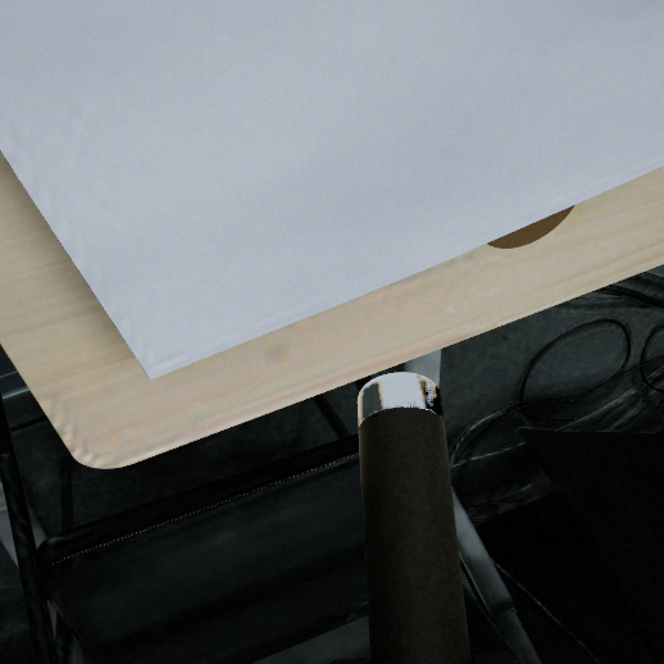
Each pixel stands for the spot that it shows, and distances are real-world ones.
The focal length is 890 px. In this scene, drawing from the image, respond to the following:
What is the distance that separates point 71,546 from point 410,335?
0.55m

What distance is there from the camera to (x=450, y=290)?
0.45 meters

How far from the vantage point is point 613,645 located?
1.91m

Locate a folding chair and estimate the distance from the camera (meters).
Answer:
[157,605], 0.997 meters

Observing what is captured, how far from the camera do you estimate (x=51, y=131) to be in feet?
0.91

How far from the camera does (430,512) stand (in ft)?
0.56

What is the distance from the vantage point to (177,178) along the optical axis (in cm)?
30.9

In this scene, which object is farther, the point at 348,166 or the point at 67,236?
the point at 348,166

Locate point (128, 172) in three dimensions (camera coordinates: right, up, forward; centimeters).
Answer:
(-6.8, 5.4, 30.0)

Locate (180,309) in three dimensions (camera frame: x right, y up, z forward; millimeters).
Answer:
(-61, 9, 356)

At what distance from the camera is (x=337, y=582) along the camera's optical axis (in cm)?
113.0

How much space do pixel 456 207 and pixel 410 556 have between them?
230 mm

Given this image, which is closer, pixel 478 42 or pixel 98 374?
pixel 478 42

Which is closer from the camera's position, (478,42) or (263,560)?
(478,42)

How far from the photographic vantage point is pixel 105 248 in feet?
1.05

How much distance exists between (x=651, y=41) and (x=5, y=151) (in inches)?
9.55

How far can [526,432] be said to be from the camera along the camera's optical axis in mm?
1902

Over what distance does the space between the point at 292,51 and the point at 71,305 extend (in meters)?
0.14
